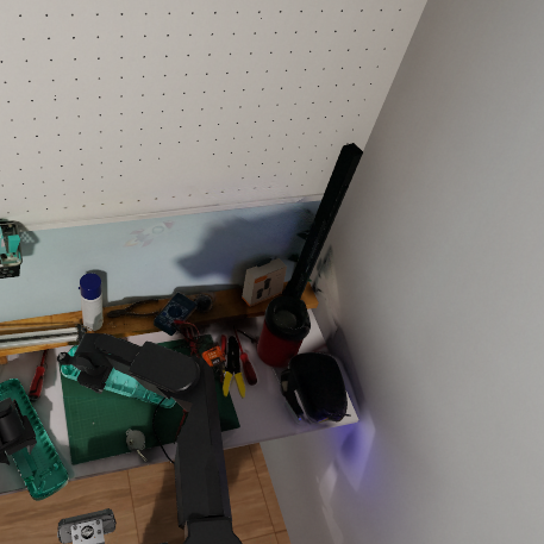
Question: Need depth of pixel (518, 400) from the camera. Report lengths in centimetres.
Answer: Approximately 110 centimetres.

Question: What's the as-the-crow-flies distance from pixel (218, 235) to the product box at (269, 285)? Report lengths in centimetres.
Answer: Approximately 26 centimetres.

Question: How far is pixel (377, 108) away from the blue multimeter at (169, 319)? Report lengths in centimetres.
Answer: Approximately 80 centimetres.

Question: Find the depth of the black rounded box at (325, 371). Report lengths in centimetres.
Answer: Approximately 166 centimetres.

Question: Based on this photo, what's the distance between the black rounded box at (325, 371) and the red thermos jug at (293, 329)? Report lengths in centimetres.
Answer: Approximately 17 centimetres.

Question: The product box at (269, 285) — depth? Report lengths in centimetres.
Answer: Approximately 172 centimetres.

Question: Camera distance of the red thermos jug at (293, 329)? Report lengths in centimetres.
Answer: Approximately 159 centimetres.

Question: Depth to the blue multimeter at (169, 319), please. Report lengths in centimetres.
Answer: Approximately 163 centimetres.

